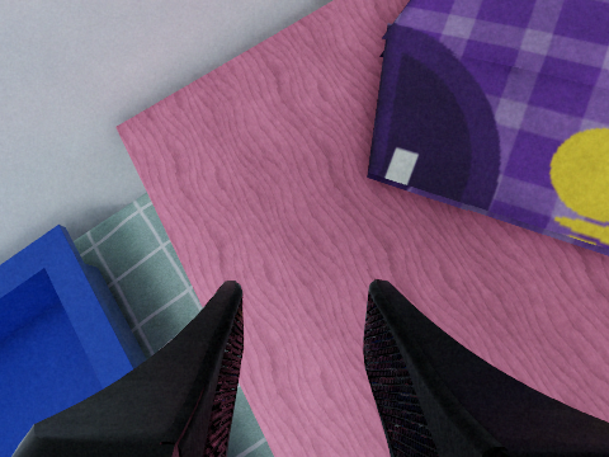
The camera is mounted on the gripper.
In this photo, does the surface at (576, 323) lie less than 300 millimetres from the point the shot was taken from?

Yep.

In this photo, does the surface at (215, 434) lie less than 32 millimetres from the point the shot was taken from?

Nope.

In this photo, does the surface at (260, 116) lie less than 100 millimetres from the point the shot was taken from?

Nope.

In this photo, does the surface at (492, 396) lie less than 40 millimetres from the point the shot was taken from?

Nope.

In this photo, does the surface at (251, 372) lie less than 100 millimetres from the point the shot was taken from?

Nope.

In this photo, does the surface at (38, 343) lie less than 700 millimetres from the point the shot was taken from?

Yep.

